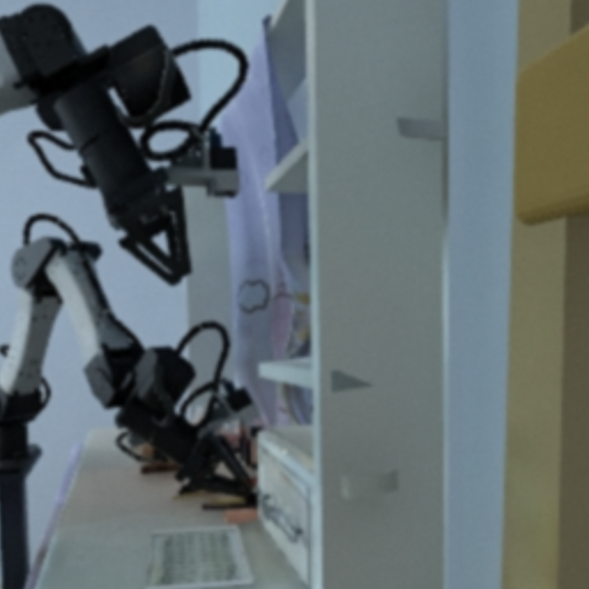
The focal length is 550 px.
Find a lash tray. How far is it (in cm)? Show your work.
Location: (196, 564)
Opposite edges: (147, 563), (245, 555)
Size in the image = sqrt((245 - 147)**2 + (563 - 555)**2) = 98 px
True size ~ 10.4 cm
Depth = focal length * true size / size in the image = 550 * 10.4 / 98 = 58.4 cm
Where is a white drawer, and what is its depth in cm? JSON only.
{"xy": [288, 486], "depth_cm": 56.1}
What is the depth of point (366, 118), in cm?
45.3
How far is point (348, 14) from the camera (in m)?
0.444
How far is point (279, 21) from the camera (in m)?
0.663
